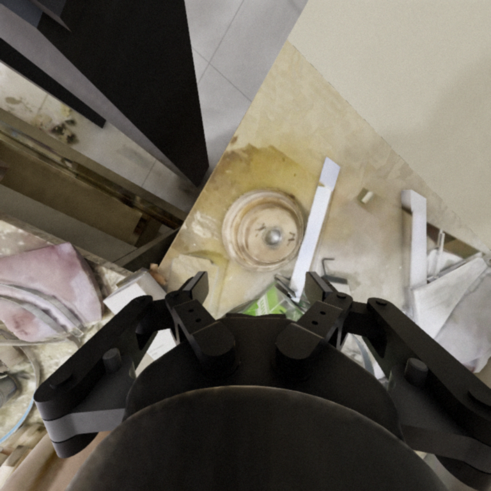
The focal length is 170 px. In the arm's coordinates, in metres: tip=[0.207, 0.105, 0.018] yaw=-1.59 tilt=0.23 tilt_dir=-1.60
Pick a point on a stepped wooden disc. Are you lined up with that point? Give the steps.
Stepped wooden disc: pixel (263, 226)
Going straight down, the gripper lands at: (247, 262)
Error right in the image ≈ 0.014 m
Error up in the image ≈ 0.044 m
Image right, in the arm's axes = (cos(yaw), sin(yaw)) = (cos(-1.59), sin(-1.59)) = (-0.019, -1.000)
Image up, in the arm's axes = (-sin(yaw), cos(yaw)) = (1.000, -0.019)
Move = error right × image right + error up × image up = 0.014 × (-0.019, -1.000) + 0.044 × (1.000, -0.019) = (0.044, -0.015) m
Target = tip + move = (0.207, 0.105) + (0.044, -0.015) = (0.251, 0.090) m
Distance to move = √(0.044² + (-0.015)²) = 0.046 m
Lined up (within 0.02 m)? 0.046 ≥ 0.02, so no
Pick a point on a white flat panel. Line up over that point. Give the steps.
White flat panel: pixel (424, 298)
Going straight down, the gripper lands at: (247, 262)
Error right in the image ≈ 0.258 m
Error up in the image ≈ -0.071 m
Image right, in the arm's axes = (cos(yaw), sin(yaw)) = (cos(-1.59), sin(-1.59)) = (-0.019, -1.000)
Image up, in the arm's axes = (-sin(yaw), cos(yaw)) = (1.000, -0.019)
Move = error right × image right + error up × image up = 0.258 × (-0.019, -1.000) + (-0.071) × (1.000, -0.019) = (-0.076, -0.257) m
Target = tip + move = (0.207, 0.105) + (-0.076, -0.257) = (0.131, -0.152) m
Distance to move = √((-0.076)² + (-0.257)²) = 0.268 m
Already lined up (within 0.02 m)? 0.268 ≥ 0.02, so no
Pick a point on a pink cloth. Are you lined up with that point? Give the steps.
Pink cloth: pixel (84, 300)
Going straight down, the gripper lands at: (247, 262)
Error right in the image ≈ -0.222 m
Error up in the image ≈ -0.061 m
Image right, in the arm's axes = (cos(yaw), sin(yaw)) = (cos(-1.59), sin(-1.59)) = (-0.019, -1.000)
Image up, in the arm's axes = (-sin(yaw), cos(yaw)) = (1.000, -0.019)
Move = error right × image right + error up × image up = -0.222 × (-0.019, -1.000) + (-0.061) × (1.000, -0.019) = (-0.057, 0.223) m
Target = tip + move = (0.207, 0.105) + (-0.057, 0.223) = (0.150, 0.328) m
Distance to move = √((-0.057)² + 0.223²) = 0.230 m
Lined up (within 0.02 m)? 0.230 ≥ 0.02, so no
